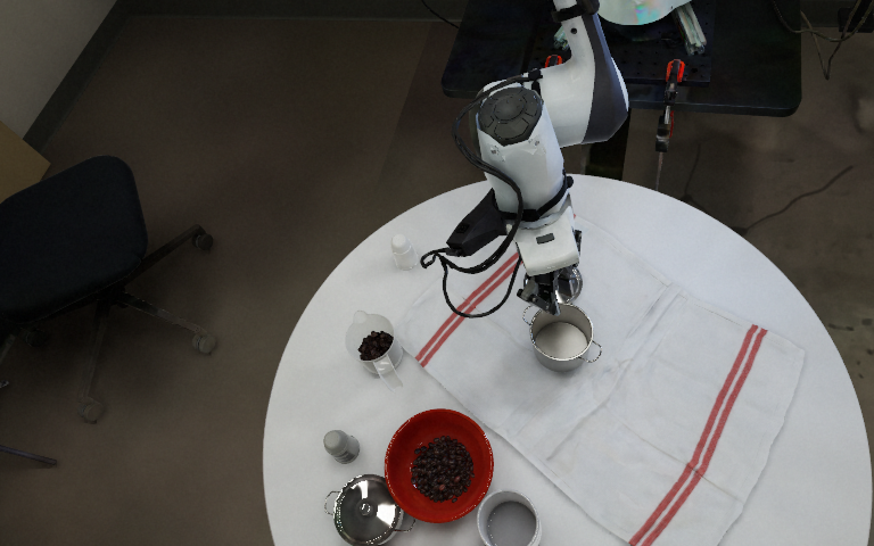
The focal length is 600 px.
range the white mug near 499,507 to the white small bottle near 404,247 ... 0.45m
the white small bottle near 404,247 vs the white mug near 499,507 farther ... The white small bottle
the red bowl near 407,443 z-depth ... 0.92m
